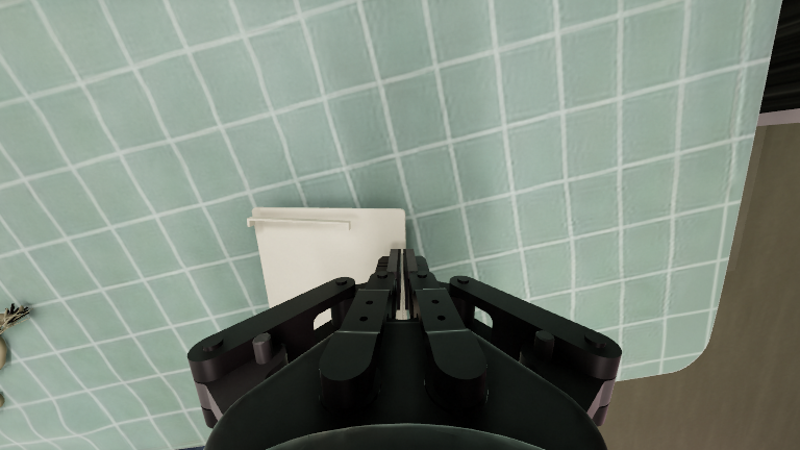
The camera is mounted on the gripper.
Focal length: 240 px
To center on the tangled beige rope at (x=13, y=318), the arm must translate left.
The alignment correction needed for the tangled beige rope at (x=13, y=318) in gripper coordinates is 12.6in left and 2.3in down.
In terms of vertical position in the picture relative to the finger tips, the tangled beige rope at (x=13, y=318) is further down.
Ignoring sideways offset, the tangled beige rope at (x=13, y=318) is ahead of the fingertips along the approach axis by 1.2in.
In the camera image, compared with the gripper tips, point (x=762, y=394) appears lower.
